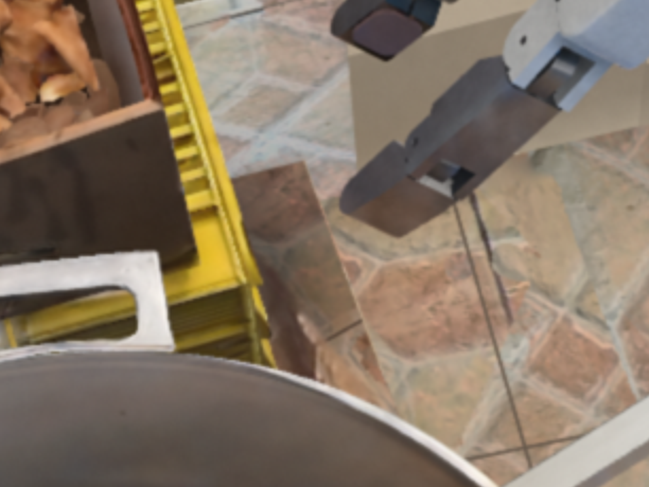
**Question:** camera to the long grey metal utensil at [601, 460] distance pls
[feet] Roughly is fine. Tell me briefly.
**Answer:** The depth of the long grey metal utensil at [601, 460] is 5 ft.

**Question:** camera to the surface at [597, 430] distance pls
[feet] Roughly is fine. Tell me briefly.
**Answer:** The depth of the surface at [597, 430] is 5 ft.

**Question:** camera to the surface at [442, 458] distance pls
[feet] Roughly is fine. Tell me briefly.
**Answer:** The depth of the surface at [442, 458] is 5 ft.

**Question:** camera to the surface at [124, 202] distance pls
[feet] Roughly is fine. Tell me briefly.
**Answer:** The depth of the surface at [124, 202] is 5 ft.

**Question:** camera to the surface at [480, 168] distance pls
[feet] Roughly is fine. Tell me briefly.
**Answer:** The depth of the surface at [480, 168] is 4 ft.

